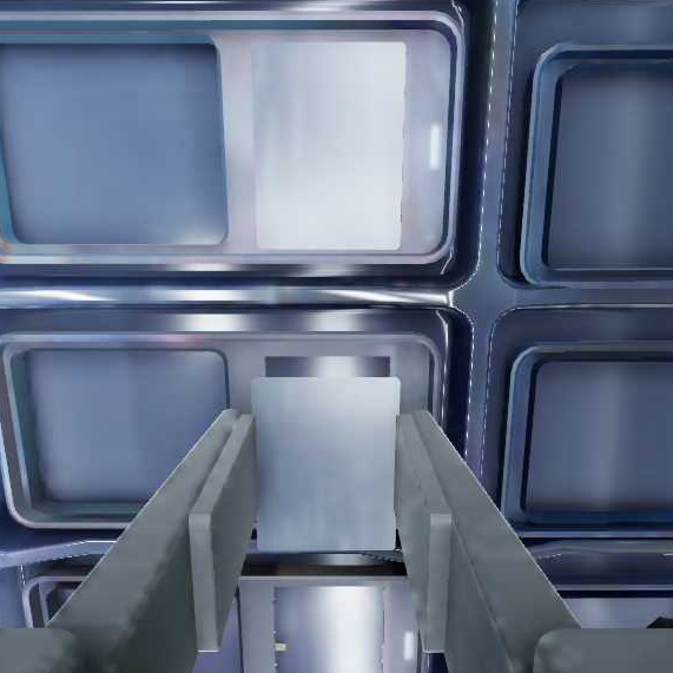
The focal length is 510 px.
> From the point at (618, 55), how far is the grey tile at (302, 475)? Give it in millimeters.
About 109 millimeters apart.
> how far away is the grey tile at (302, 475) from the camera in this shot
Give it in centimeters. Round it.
I'd say 11 centimeters.
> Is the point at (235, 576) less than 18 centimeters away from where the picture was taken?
yep
